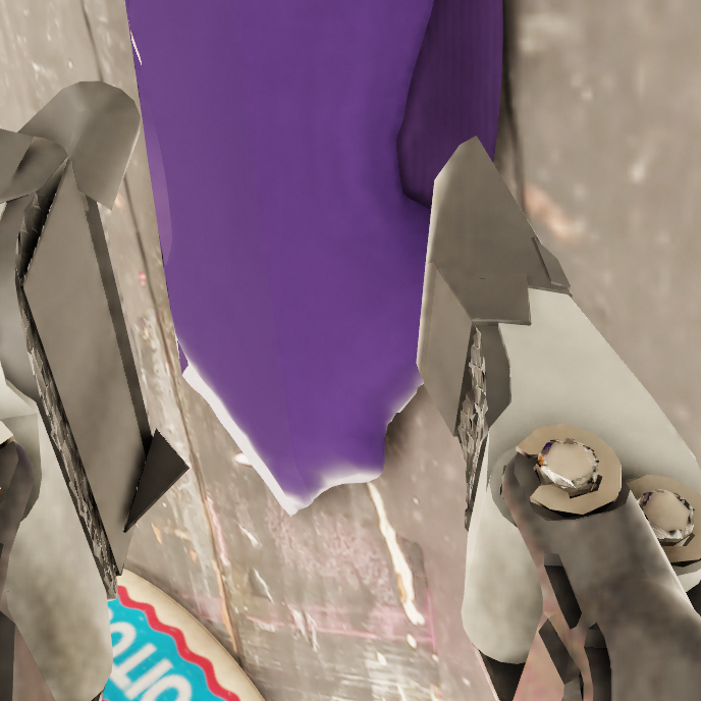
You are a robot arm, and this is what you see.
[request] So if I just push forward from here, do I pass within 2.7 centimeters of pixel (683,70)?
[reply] no
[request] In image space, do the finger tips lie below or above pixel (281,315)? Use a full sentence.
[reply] In the photo, the finger tips are above pixel (281,315).
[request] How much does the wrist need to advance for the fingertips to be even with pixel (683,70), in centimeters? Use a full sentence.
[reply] In the gripper's forward direction, the gap from the tips to pixel (683,70) measures 2.1 centimeters.
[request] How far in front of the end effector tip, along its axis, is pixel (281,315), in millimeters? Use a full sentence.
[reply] Pixel (281,315) lies ahead of the gripper tips, along the gripper axis, by 32 millimeters.
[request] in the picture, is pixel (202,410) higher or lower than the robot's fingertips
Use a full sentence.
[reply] Pixel (202,410) is lower in the picture.
